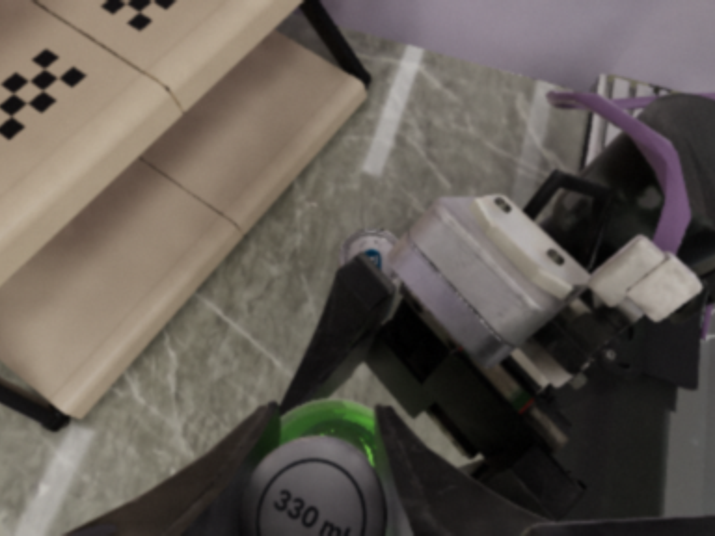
Out of pixel column 94, row 438 and pixel column 516, row 201, closest to the camera is pixel column 94, row 438.
Measured point to point, pixel column 626, row 40 and pixel column 246, row 499 are 67 centimeters apart.
In camera coordinates, pixel column 151, row 469 has a depth of 44 centimeters.
Pixel column 626, row 40 sits 57 centimeters from the camera.
Looking through the camera, pixel column 246, row 499 is about 9 centimeters away.
Of the two, pixel column 188, row 21 and pixel column 159, row 486, the farther is pixel column 188, row 21.
In the real scene, pixel column 159, row 486 and pixel column 94, row 438 are separated by 44 centimeters, point to point.
